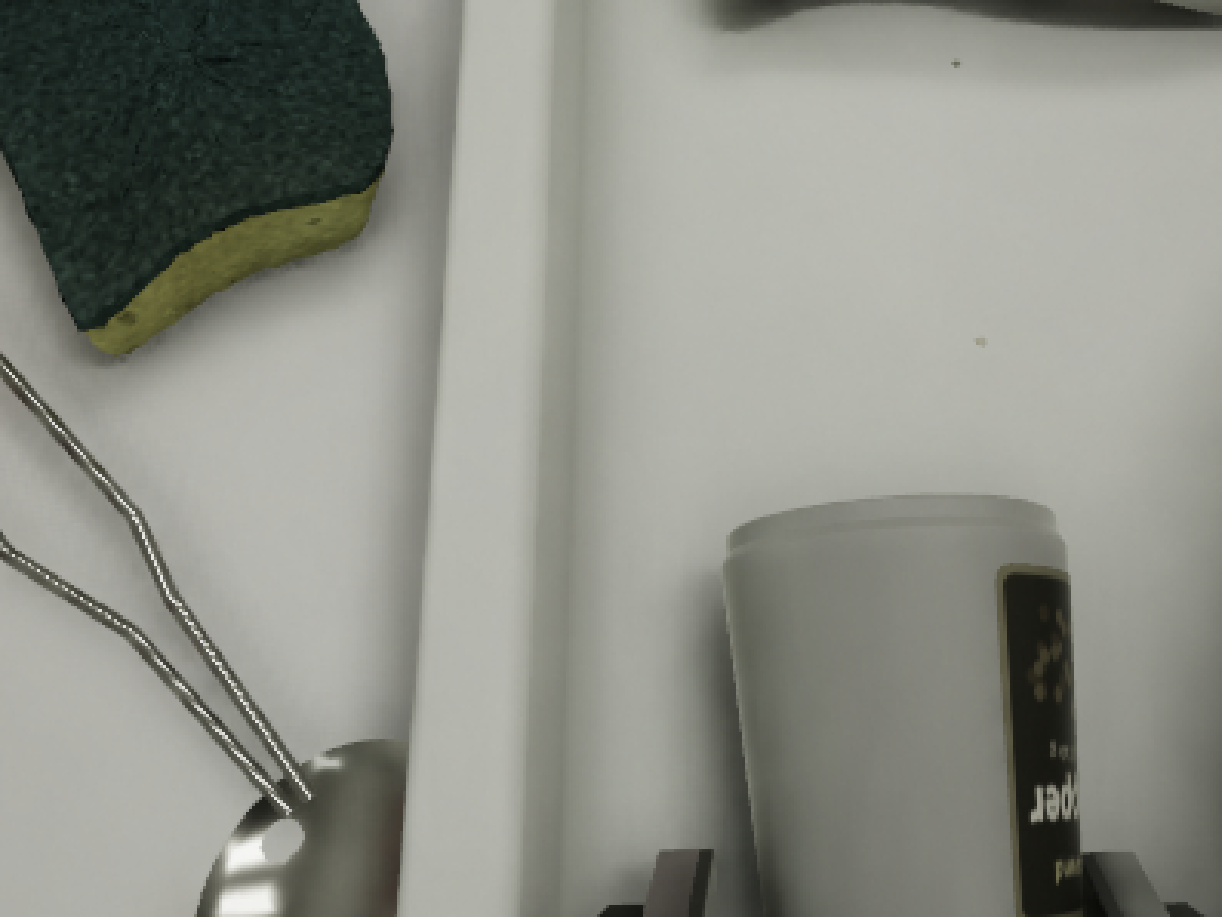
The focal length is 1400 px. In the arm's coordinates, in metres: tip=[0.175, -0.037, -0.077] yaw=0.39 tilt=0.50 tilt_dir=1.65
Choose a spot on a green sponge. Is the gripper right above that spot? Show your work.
Green sponge: pixel (183, 96)
Spot straight below the gripper: (876, 911)
Gap right in the image ≈ -0.097 m
Gap up in the image ≈ 0.104 m
Image right, in the arm's axes = (cos(yaw), sin(yaw)) = (cos(0.39), sin(0.39)) = (0.925, 0.380)
Image up, in the arm's axes = (-sin(yaw), cos(yaw)) = (-0.380, 0.925)
Move = gap right × image right + gap up × image up = -0.097 × (0.925, 0.380) + 0.104 × (-0.380, 0.925) = (-0.129, 0.059) m
Goal = tip + move = (0.175, -0.037) + (-0.129, 0.059) = (0.046, 0.022) m
Distance to move = √((-0.129)² + 0.059²) = 0.142 m
Lined up (within 0.02 m)? 0.142 ≥ 0.02, so no
